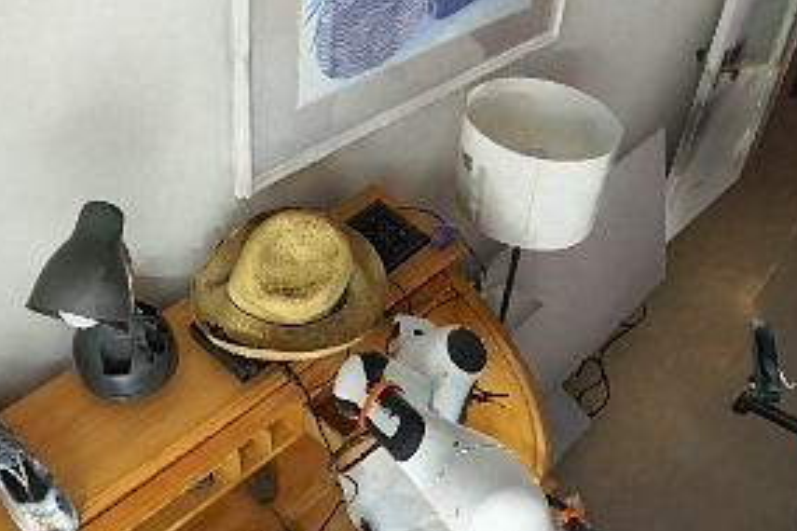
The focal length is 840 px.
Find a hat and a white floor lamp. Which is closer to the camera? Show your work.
Hat: pixel (309, 264), depth ≈ 123.9 cm
White floor lamp: pixel (538, 202), depth ≈ 159.2 cm
Depths: 123.9 < 159.2
Closer: hat
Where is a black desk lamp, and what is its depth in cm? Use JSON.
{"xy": [79, 269], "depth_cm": 79.9}
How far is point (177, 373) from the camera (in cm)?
118.0
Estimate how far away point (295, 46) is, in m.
1.26
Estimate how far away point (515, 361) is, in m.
1.47
